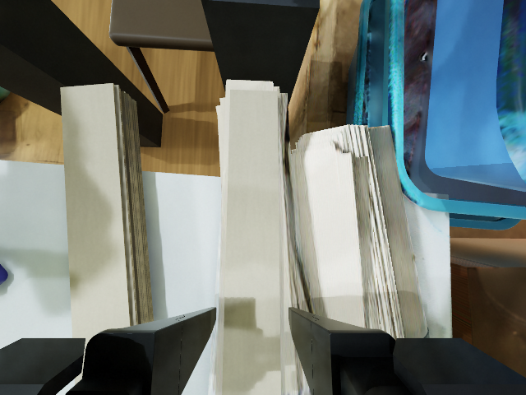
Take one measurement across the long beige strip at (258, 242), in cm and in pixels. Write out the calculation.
True span ≈ 4.5 cm
Edge pixels: (226, 242), (279, 242)
Span in the image = 279 − 226 = 53 px
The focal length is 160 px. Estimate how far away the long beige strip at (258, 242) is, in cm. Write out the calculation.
Depth = focal length × true span / span in the image = 160 × 4.5 / 53 = 13.6 cm
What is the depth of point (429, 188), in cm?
19.6
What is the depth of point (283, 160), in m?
0.156
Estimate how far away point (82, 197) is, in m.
0.140
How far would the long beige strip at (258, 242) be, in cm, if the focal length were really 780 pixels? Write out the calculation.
Depth = focal length × true span / span in the image = 780 × 4.5 / 53 = 66.2 cm
